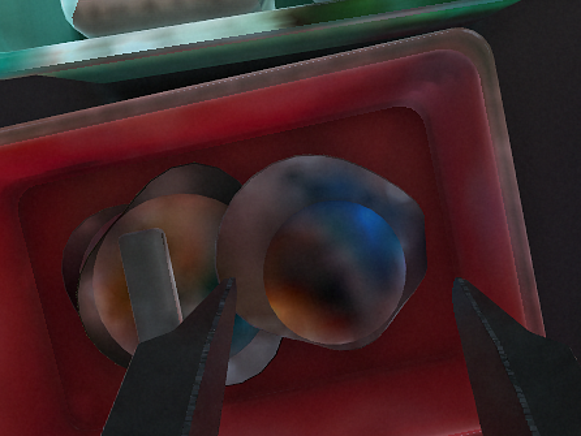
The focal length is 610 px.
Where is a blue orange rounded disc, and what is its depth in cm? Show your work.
Pixel: (344, 232)
Endpoints: (220, 224), (424, 276)
Apparent span = √((424 − 220)² + (276 − 224)²) = 211 px
Actual span ≈ 6.6 cm
Distance from the camera = focal length × actual span / apparent span = 610 × 6.6 / 211 = 19.1 cm
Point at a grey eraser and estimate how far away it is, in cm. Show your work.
Pixel: (145, 290)
Endpoints: (127, 289), (174, 279)
Apparent span = √((174 − 127)² + (289 − 279)²) = 48 px
Actual span ≈ 1.3 cm
Distance from the camera = focal length × actual span / apparent span = 610 × 1.3 / 48 = 16.5 cm
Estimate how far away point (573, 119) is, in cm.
19.3
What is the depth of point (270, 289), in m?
0.186
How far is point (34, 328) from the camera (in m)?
0.193
